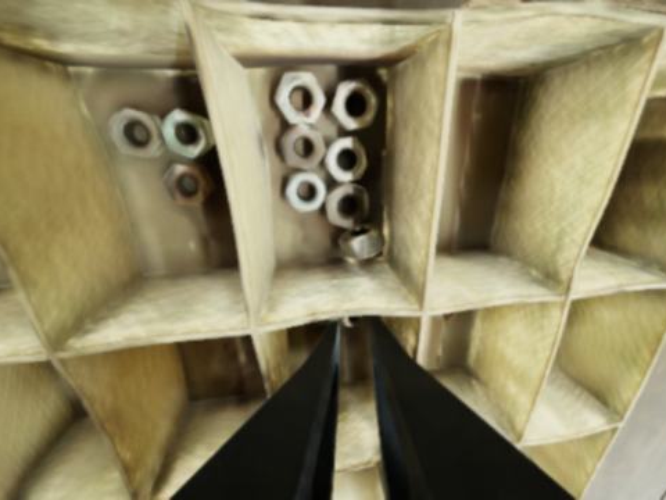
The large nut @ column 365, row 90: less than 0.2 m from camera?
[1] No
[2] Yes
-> [2] Yes
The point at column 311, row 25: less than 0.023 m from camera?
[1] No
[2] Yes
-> [1] No
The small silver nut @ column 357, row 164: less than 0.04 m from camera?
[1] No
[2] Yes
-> [1] No
